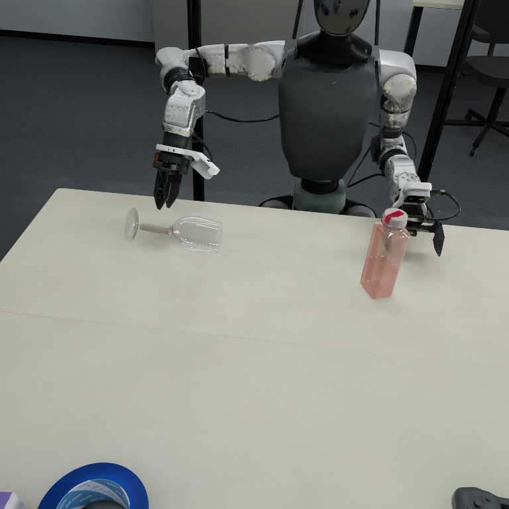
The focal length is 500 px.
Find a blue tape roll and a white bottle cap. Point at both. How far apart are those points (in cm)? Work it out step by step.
Blue tape roll: pixel (116, 479), depth ~ 56.1 cm
White bottle cap: pixel (395, 215), depth ~ 80.7 cm
Difference in the image plane ~ 49.7 cm
Depth difference = 80.7 - 56.1 = 24.6 cm
Distance = sqrt(difference in the image plane**2 + depth difference**2) = sqrt(49.7**2 + 24.6**2) = 55.5 cm
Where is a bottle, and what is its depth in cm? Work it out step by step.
Location: (379, 270)
Edges: (366, 255), (400, 264)
Size in the image = sqrt((400 - 366)**2 + (264 - 255)**2) = 35 px
Physical size ~ 6.2 cm
Distance from the camera = focal length * physical size / size in the image = 500 * 6.2 / 35 = 88.6 cm
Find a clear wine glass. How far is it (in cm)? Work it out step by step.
Location: (204, 240)
Edges: (124, 224), (221, 237)
Size in the image = sqrt((221 - 124)**2 + (237 - 224)**2) = 98 px
Physical size ~ 18.8 cm
Distance from the camera = focal length * physical size / size in the image = 500 * 18.8 / 98 = 95.9 cm
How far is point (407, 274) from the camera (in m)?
0.95
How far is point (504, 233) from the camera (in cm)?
107.6
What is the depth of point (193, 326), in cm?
81.8
